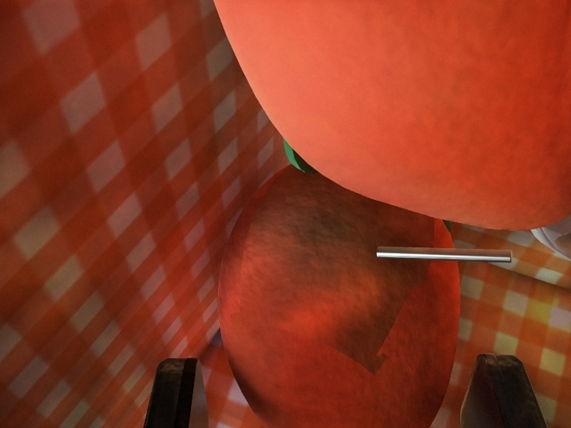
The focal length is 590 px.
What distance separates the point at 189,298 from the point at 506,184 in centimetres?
7.8

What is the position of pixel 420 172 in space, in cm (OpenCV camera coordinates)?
(1.0, -0.3, 4.6)

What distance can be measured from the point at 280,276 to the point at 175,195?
0.78 inches

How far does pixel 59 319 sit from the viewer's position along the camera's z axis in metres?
0.077

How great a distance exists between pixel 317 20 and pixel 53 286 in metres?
0.051

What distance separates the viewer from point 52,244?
6.8 centimetres

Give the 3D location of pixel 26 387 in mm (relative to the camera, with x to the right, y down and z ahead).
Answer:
(-34, 23, 77)

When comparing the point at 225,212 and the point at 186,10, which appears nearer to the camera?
the point at 186,10

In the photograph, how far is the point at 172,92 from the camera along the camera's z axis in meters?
0.074

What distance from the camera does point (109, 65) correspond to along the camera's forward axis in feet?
0.201

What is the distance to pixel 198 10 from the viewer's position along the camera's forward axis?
0.231 feet

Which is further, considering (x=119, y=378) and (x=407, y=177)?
(x=119, y=378)

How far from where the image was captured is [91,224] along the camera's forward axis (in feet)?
0.238

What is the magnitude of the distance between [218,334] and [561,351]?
7.8cm

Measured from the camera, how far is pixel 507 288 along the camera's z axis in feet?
0.452

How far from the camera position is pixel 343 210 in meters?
0.092

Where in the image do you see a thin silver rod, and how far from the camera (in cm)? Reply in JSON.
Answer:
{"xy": [468, 257], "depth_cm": 7.6}
